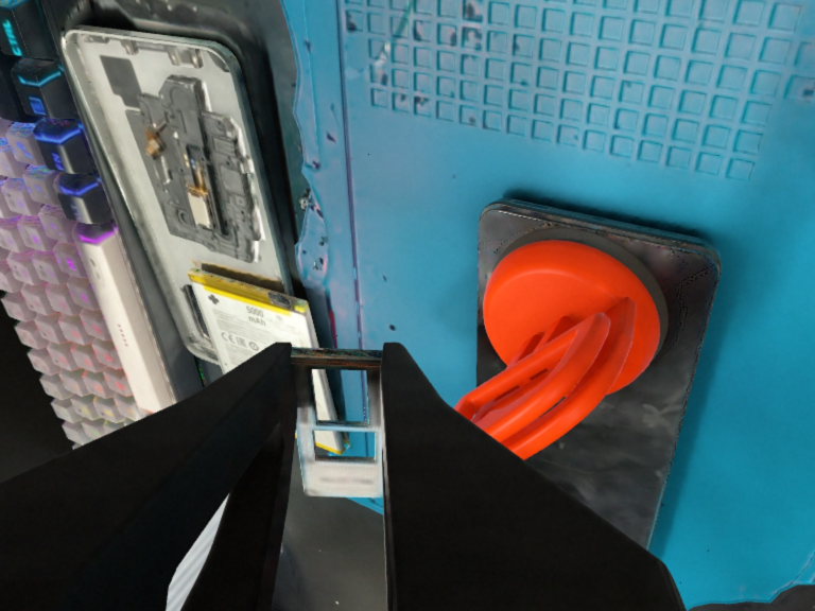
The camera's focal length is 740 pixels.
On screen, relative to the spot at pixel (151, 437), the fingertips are higher.
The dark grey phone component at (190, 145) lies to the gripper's left.
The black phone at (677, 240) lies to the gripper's right.
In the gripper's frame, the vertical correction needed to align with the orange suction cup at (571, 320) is 4.3 cm down.
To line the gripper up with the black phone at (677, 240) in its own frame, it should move 8.9 cm right and 1.9 cm down.
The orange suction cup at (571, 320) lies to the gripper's right.
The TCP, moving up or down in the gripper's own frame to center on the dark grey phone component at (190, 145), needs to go 1.8 cm down.
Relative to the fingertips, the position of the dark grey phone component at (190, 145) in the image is higher.
